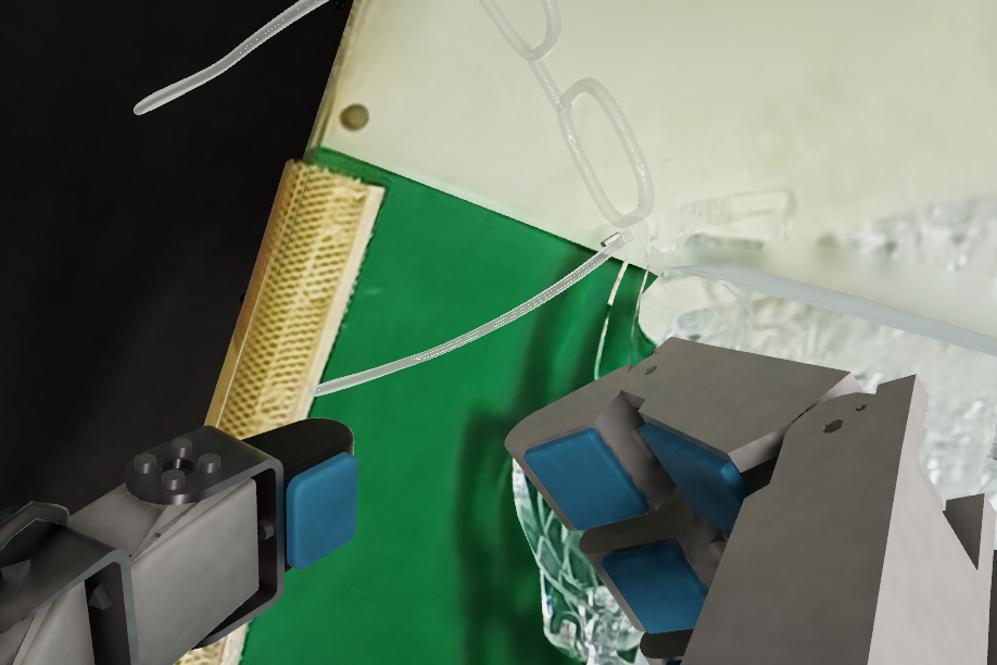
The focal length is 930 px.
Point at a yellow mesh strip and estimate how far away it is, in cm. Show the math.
Position in the image: (342, 235)
Opposite edges: (246, 290), (349, 322)
Apparent size = sqrt((349 - 246)^2 + (322 - 290)^2) = 108 px
Actual size ≈ 4.1 cm
Distance from the camera = focal length * actual size / apparent size = 930 * 4.1 / 108 = 35.3 cm
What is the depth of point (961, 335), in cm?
36.7
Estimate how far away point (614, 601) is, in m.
0.320
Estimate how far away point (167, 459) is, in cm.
17.4
